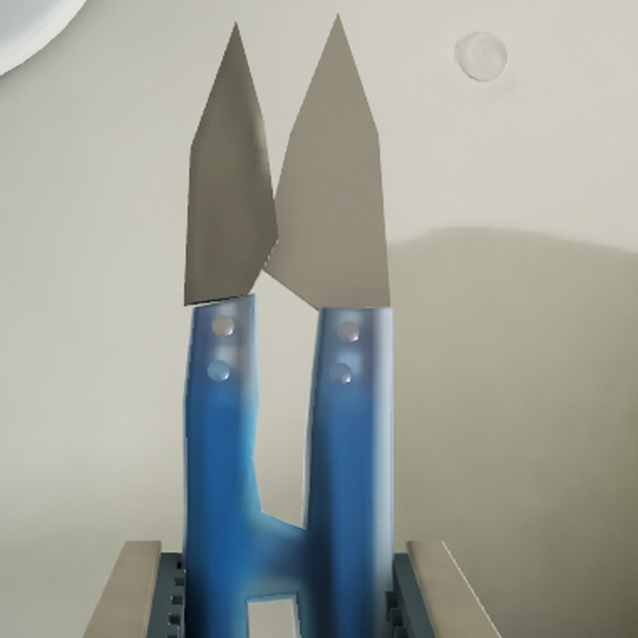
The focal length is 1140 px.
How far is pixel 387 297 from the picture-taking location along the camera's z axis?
13.4cm

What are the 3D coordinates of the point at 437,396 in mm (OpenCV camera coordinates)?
(28, 18, 269)

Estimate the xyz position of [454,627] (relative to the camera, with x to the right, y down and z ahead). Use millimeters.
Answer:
(13, 29, 108)

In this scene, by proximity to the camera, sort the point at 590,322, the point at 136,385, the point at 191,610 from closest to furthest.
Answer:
the point at 191,610, the point at 136,385, the point at 590,322

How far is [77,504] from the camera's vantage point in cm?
25.0

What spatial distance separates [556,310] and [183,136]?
9.8 cm

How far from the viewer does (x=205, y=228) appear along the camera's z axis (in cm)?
13.3

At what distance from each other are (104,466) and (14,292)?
4.5cm

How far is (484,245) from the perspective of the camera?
10.91 inches

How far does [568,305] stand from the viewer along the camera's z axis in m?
0.278

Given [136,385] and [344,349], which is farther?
[136,385]

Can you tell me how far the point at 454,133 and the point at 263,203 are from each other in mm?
154

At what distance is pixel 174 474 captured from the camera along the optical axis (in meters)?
0.255

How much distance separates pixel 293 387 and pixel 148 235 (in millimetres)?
49

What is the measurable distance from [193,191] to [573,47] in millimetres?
181

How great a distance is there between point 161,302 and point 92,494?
1.84 inches

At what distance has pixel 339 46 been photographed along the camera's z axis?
0.472 ft

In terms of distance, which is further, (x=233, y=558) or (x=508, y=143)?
(x=508, y=143)

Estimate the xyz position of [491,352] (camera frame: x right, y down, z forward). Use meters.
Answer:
(0.041, 0.008, 0.273)

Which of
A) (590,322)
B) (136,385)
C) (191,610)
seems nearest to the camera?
(191,610)

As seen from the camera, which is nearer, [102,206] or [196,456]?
[196,456]

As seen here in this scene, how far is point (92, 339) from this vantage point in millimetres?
257

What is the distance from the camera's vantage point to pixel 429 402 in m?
0.268
